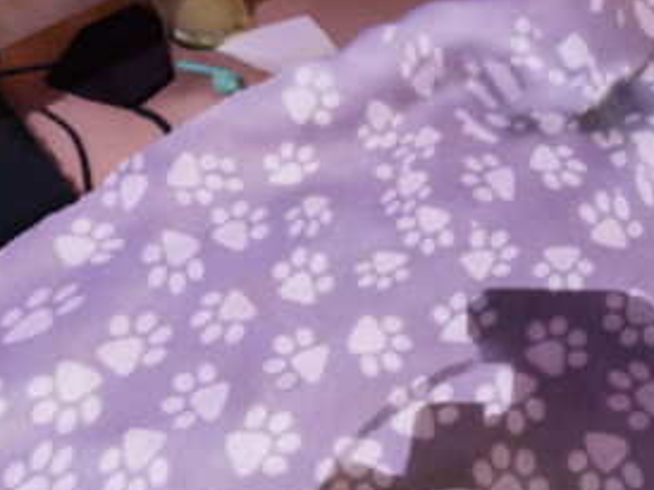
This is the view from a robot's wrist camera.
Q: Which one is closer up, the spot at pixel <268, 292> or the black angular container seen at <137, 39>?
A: the spot at pixel <268, 292>
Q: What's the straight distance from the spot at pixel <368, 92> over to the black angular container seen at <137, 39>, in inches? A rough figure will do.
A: 8 inches
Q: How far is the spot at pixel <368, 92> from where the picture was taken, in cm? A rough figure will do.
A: 41 centimeters
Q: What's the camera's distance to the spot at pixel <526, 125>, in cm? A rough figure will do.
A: 39 centimeters
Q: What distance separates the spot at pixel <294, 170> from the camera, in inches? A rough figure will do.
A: 16 inches
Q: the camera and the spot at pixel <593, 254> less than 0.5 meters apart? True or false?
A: true
